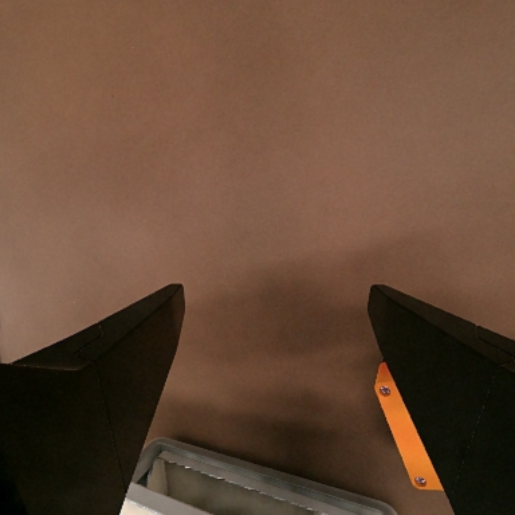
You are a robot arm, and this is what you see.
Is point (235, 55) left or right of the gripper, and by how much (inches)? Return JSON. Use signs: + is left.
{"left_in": 1.0}
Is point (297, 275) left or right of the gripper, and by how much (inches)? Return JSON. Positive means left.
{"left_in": -1.3}
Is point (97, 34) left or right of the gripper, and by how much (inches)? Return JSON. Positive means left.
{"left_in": 7.4}
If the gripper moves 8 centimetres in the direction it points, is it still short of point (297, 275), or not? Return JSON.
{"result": true}
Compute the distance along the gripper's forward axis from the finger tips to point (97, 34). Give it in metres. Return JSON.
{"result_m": 0.335}
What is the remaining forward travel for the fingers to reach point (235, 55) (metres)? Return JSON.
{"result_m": 0.246}
